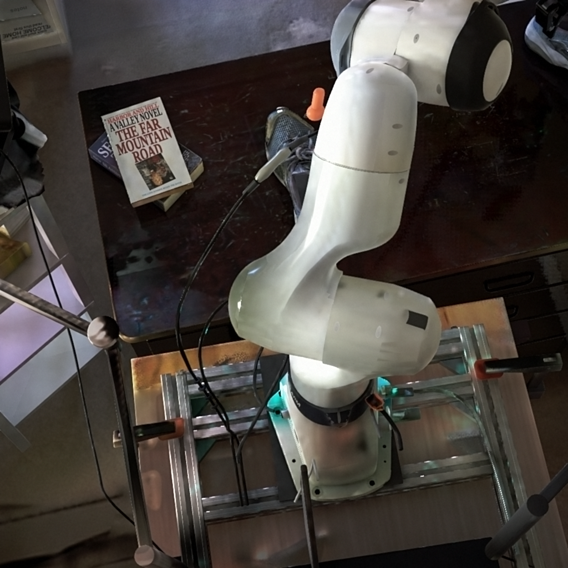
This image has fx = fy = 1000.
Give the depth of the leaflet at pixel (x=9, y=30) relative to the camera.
~9 feet
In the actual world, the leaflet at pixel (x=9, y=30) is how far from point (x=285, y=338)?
~6 feet
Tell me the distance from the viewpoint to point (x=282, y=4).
~9 feet
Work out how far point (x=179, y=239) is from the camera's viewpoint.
~5 feet
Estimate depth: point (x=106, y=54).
~9 feet
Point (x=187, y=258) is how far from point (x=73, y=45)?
~4 feet
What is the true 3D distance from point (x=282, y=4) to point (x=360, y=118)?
~6 feet
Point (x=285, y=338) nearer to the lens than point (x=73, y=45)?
yes
